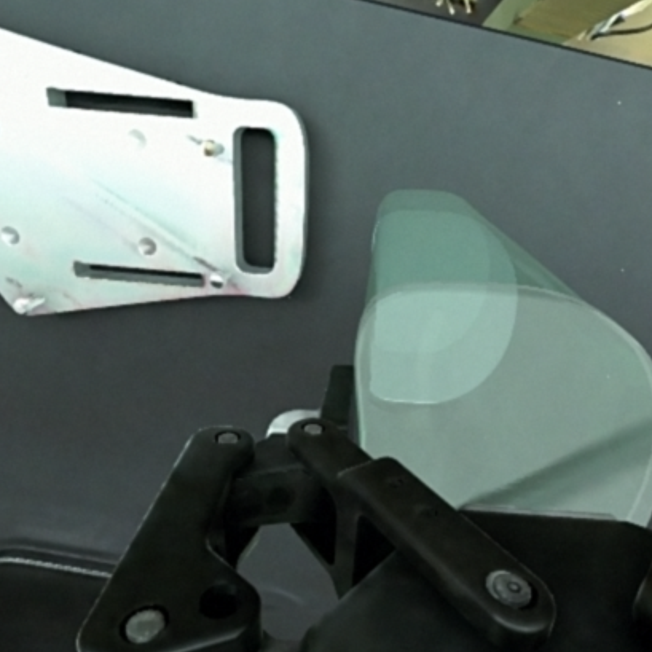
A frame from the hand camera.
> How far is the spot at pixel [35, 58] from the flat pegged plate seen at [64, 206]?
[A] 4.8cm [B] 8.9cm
[B]
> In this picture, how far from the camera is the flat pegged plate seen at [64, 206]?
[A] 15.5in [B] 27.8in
[A]
